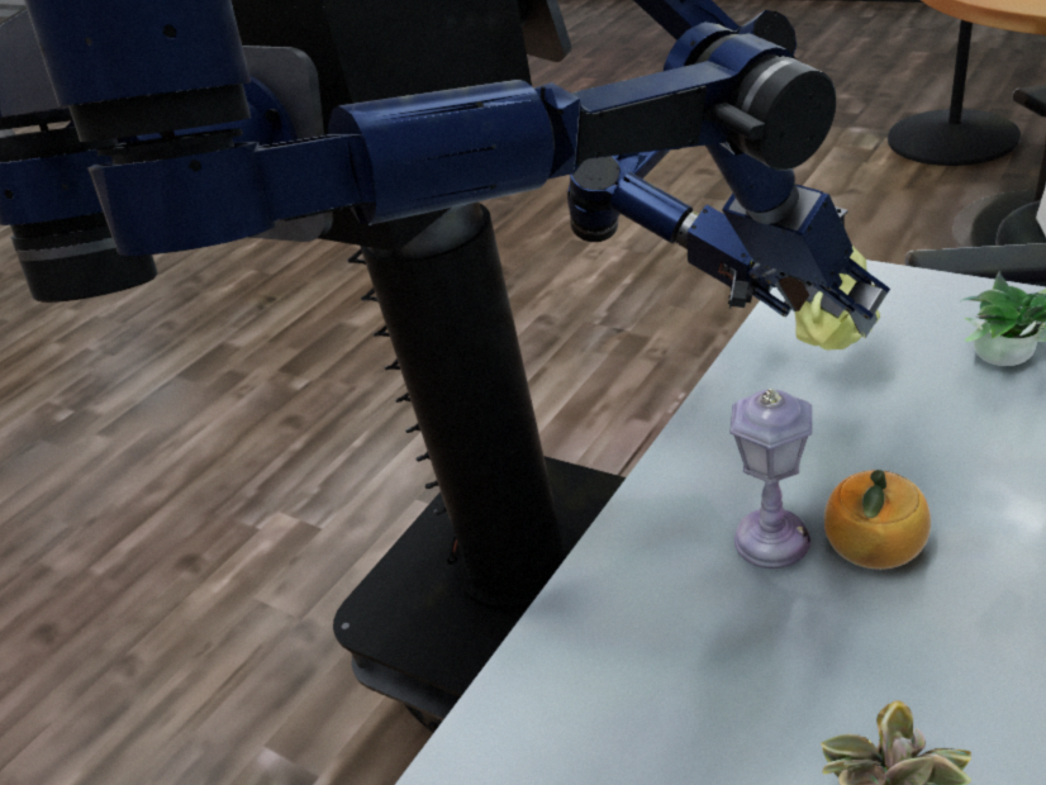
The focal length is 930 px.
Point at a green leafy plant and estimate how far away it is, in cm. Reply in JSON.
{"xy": [1003, 314], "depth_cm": 106.3}
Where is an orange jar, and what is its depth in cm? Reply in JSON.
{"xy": [911, 537], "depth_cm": 87.1}
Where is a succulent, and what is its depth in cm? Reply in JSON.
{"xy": [888, 770], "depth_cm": 67.5}
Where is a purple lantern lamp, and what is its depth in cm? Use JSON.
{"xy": [766, 437], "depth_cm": 82.0}
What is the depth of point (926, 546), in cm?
92.1
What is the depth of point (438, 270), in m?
1.061
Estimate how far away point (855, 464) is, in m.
1.022
